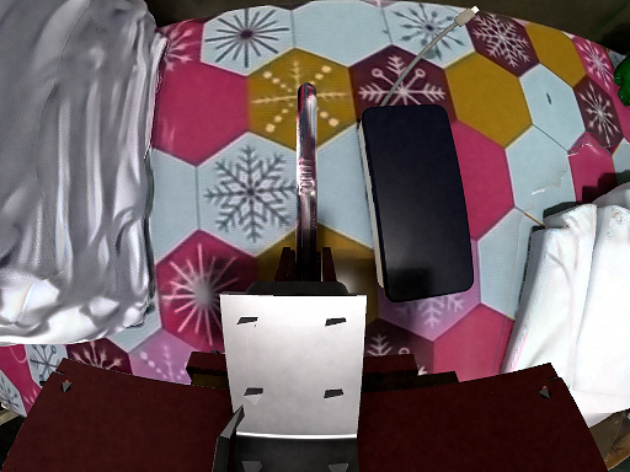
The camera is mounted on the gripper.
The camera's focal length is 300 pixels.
Input: Give the along-axis distance from the fingertip plane to the smartphone at pixel (442, 266). No need to be exact.
Output: 4 cm
Input: Find the offset of the grey charging cable at pixel (459, 22) from the fingertip point, expressed in the gripper frame. No need to be exact.
Output: 11 cm to the right / 15 cm up / 9 cm forward
Input: Up or down, and how much, to bring the fingers in line with the smartphone at pixel (442, 266) in the wrist camera picture? No need to be exact.
Output: 3 cm down
Input: Relative to the TCP, is the smartphone at pixel (442, 266) off to the right?
Output: Yes
